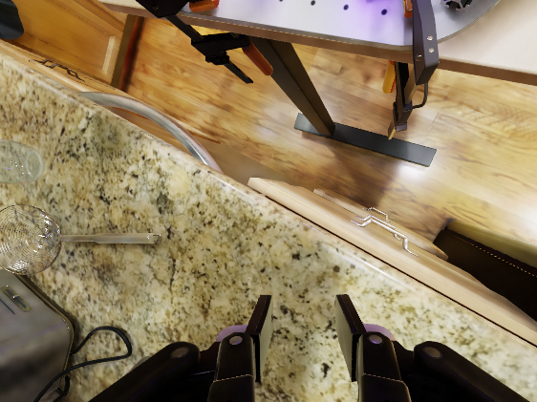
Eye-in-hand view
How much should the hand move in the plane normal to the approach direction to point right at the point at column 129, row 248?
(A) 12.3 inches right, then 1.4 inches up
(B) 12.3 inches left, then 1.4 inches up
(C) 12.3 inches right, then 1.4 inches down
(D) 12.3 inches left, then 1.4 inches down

(D) 12.3 inches left, then 1.4 inches down

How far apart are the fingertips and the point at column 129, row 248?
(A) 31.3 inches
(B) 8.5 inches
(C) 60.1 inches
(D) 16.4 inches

(D) 16.4 inches

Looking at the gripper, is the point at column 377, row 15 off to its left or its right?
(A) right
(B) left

(A) right

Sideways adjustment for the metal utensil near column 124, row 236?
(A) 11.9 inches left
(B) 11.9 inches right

(A) 11.9 inches left

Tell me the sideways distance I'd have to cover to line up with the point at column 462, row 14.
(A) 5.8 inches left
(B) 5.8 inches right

(B) 5.8 inches right

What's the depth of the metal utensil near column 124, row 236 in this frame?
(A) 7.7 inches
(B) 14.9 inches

(B) 14.9 inches

